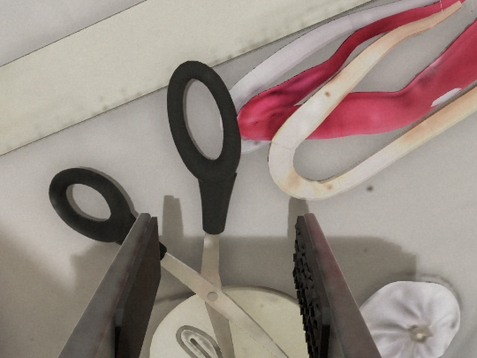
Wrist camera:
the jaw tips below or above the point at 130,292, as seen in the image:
above
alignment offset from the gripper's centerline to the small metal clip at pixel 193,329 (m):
0.018 to the left / 0.068 down
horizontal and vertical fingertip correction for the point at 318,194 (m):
0.038 to the right / 0.004 up
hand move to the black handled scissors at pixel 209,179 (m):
0.008 to the left / 0.013 up / 0.029 forward
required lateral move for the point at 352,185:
right
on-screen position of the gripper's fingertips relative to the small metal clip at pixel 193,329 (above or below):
above
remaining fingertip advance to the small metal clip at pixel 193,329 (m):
0.038
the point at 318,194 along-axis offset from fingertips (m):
0.035
